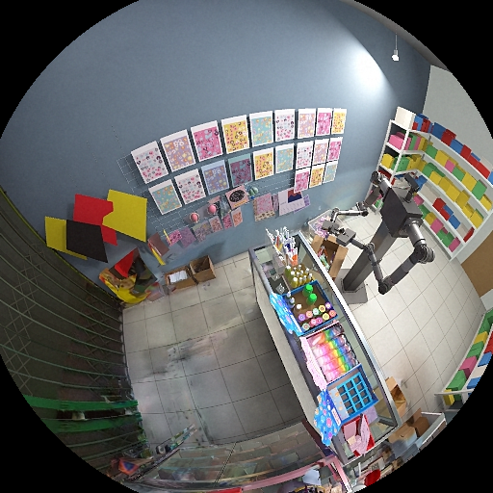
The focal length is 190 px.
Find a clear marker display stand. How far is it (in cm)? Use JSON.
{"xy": [279, 261], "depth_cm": 96.1}
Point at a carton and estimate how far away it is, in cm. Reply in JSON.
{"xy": [185, 282], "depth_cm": 214.2}
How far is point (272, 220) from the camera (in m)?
2.26
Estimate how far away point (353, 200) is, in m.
2.72
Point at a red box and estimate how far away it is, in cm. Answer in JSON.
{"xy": [350, 427], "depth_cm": 45.8}
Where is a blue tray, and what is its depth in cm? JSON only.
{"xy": [331, 418], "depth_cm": 49.0}
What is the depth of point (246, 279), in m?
2.27
